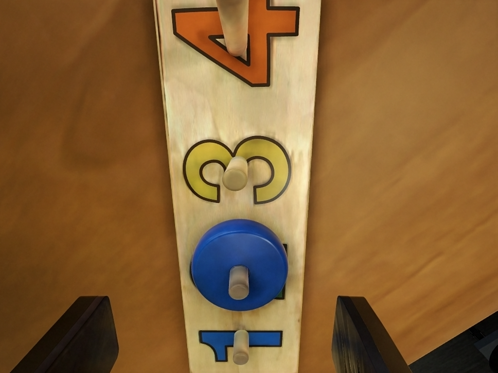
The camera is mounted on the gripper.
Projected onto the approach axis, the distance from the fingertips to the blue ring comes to 2 cm.
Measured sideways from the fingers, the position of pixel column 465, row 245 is 11 cm to the right.
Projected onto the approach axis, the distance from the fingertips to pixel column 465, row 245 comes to 4 cm.
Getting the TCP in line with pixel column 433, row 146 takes 8 cm to the right and 4 cm up.
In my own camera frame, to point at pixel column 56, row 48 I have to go up.
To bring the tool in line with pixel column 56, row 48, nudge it left.
